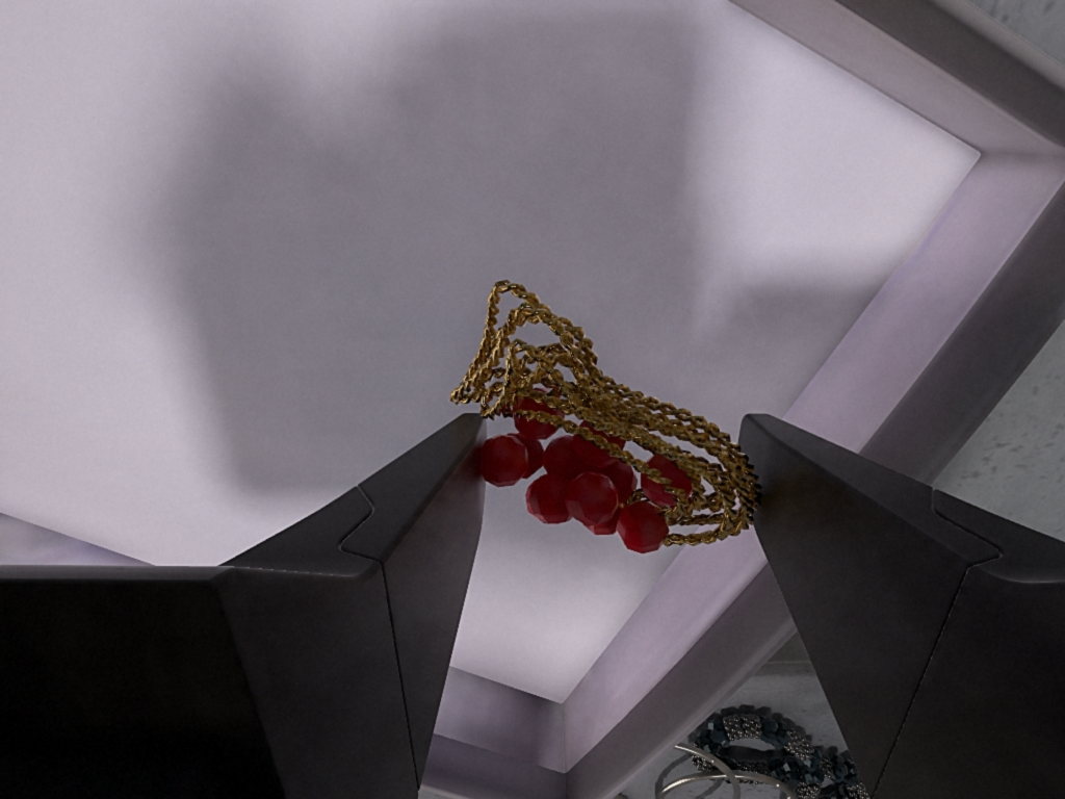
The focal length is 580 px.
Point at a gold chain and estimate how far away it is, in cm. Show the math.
Location: (571, 465)
Edges: (472, 360), (722, 540)
Size in the image = √((722 - 472)² + (540 - 360)²) = 308 px
Actual size ≈ 5.1 cm
Distance = focal length · actual size / size in the image = 580 · 5.1 / 308 = 9.6 cm
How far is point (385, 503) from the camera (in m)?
0.07
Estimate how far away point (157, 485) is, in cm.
16.0
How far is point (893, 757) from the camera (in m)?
0.07
